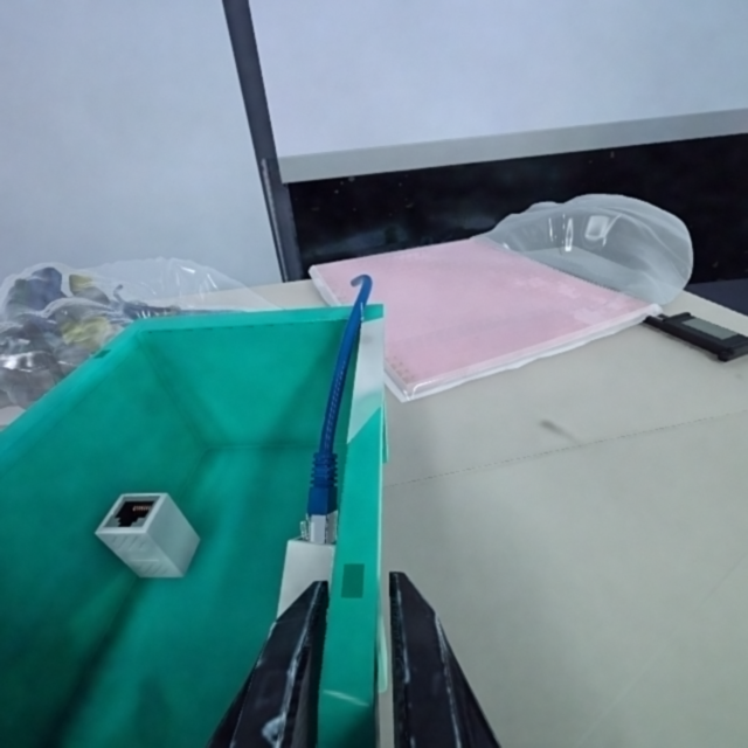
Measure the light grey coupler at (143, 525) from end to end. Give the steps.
Physical span ≈ 4.0 cm
Opposite edges: (117, 500), (188, 568)
Span in pixels = √((188 - 117)² + (568 - 500)²) = 98 px
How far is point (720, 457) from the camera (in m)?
0.233
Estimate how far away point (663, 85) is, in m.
0.646
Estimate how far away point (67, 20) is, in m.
0.491
